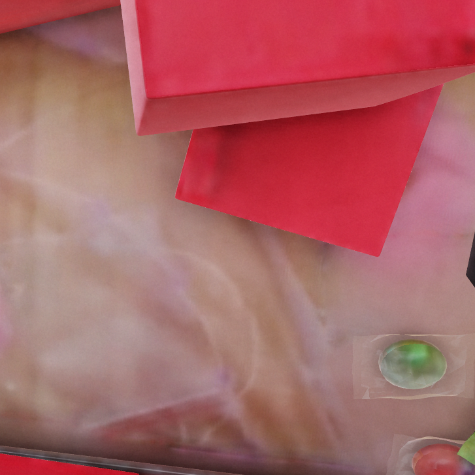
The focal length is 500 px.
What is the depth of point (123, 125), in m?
0.20
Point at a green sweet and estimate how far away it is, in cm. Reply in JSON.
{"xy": [390, 376], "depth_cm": 20.2}
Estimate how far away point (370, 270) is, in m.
0.21
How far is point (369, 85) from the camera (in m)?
0.10
